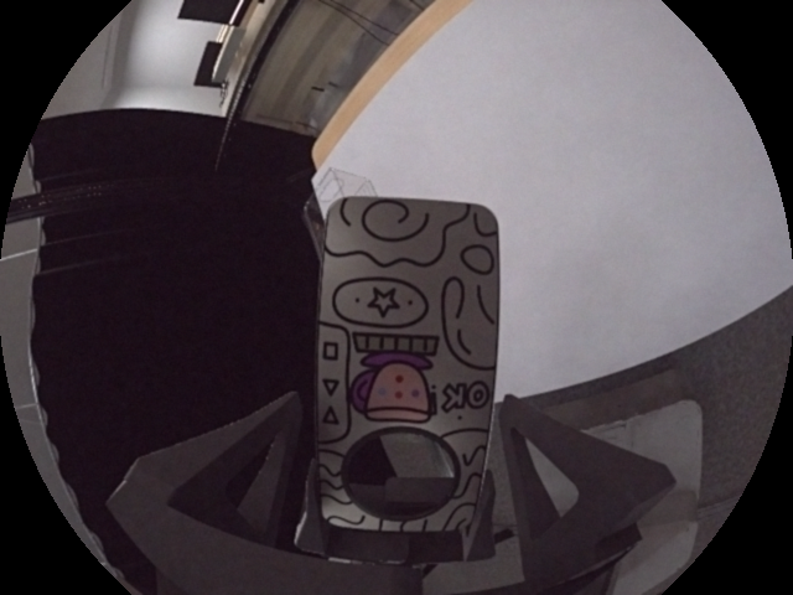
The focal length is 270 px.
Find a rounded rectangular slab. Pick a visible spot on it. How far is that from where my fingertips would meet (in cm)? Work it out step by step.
Where the fingertips would meet: pixel (400, 408), depth ≈ 11.0 cm
Rounded rectangular slab: pixel (382, 267), depth ≈ 11.4 cm
Forward = object depth - fingertip depth = 11.4 - 11.0 = 0.4 cm
Right of the fingertips ≈ -0.8 cm
Down from the fingertips ≈ -6.0 cm
Straight-line distance = √(forward² + right² + down²) = √(0.4² + (-0.8)² + (-6.0)²) = 6.1 cm
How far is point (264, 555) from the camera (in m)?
0.03
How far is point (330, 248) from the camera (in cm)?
11.5
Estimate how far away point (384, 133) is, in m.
0.37
